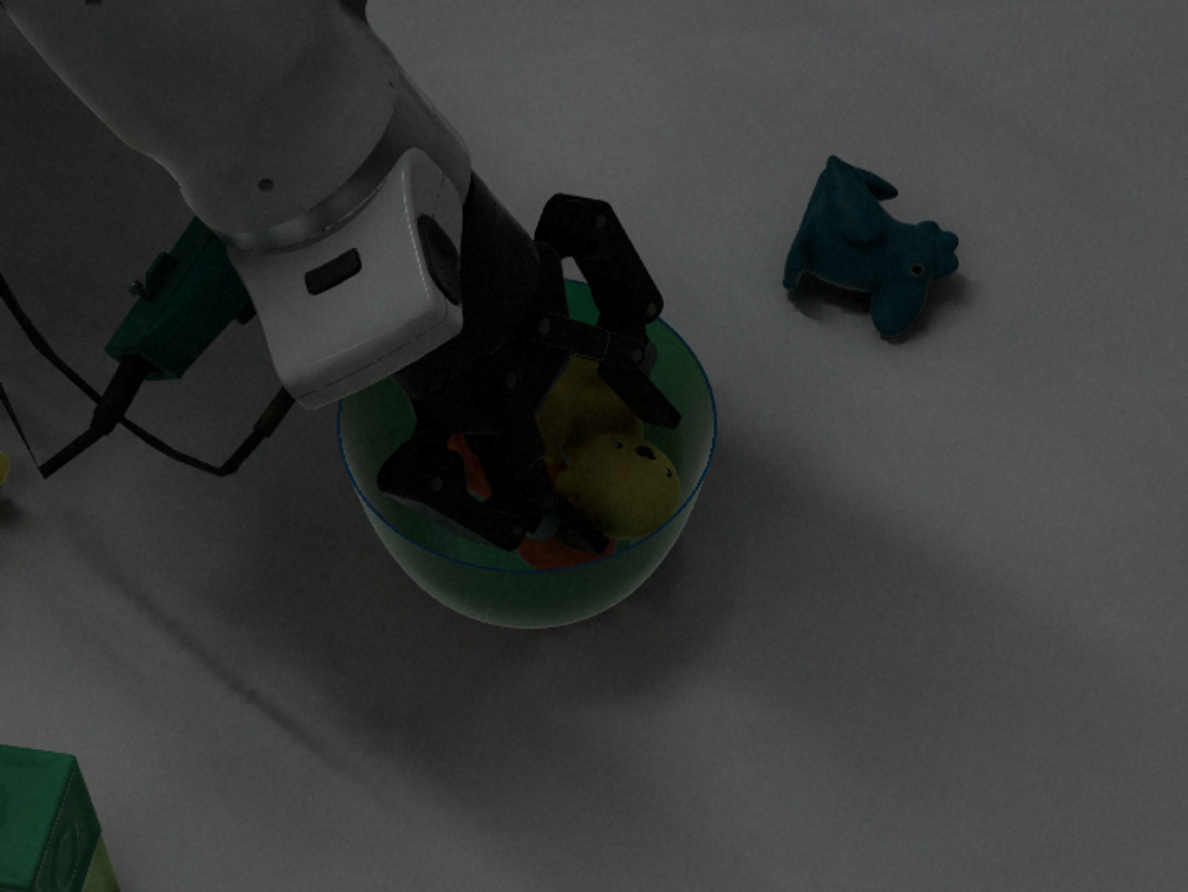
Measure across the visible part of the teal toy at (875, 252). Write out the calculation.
True size: about 6.7 cm
Endpoints: (802, 217), (933, 279)
Size in the image = sqrt((933 - 802)^2 + (279 - 217)^2) = 145 px
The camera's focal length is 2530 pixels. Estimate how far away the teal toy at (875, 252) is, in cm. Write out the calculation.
Distance from the camera = focal length * true size / size in the image = 2530 * 6.7 / 145 = 116.9 cm
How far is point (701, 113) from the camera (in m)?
1.234
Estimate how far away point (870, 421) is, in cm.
113.7
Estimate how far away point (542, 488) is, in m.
0.983
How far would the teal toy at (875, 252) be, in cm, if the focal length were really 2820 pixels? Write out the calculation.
Distance from the camera = focal length * true size / size in the image = 2820 * 6.7 / 145 = 130.3 cm
